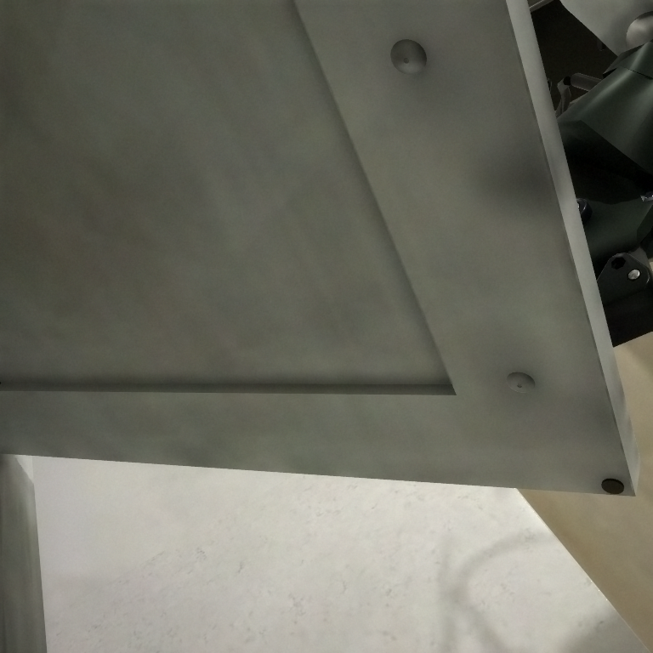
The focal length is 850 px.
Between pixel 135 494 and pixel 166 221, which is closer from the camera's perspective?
pixel 166 221

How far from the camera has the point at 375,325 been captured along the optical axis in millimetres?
321

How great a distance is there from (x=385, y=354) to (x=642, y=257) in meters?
0.11

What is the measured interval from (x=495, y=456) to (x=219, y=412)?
12.9 cm

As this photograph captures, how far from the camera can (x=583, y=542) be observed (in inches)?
79.43

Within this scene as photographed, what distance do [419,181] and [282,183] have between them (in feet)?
0.17

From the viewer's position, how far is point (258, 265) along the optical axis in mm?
322

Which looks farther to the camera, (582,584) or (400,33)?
(582,584)

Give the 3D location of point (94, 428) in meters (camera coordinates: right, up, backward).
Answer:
(-0.123, -0.054, -0.450)

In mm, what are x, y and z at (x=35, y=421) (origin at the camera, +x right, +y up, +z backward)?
(-161, -53, -470)

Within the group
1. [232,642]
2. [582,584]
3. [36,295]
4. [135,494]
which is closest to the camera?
[36,295]

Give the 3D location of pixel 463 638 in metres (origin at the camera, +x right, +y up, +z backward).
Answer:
(0.145, -0.330, -0.898)

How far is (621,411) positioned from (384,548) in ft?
2.48

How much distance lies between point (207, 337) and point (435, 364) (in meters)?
0.10

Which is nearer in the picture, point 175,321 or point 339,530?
point 175,321

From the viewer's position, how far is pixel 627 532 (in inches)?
78.45

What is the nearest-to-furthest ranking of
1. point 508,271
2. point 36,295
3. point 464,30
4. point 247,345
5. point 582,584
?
point 464,30
point 508,271
point 247,345
point 36,295
point 582,584

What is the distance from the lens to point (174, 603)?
42.79 inches

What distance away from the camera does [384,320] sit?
1.040 ft

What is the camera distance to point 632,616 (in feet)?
6.03

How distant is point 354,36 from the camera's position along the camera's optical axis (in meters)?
0.23

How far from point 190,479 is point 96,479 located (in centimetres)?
18.4

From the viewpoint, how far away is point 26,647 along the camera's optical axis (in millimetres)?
420
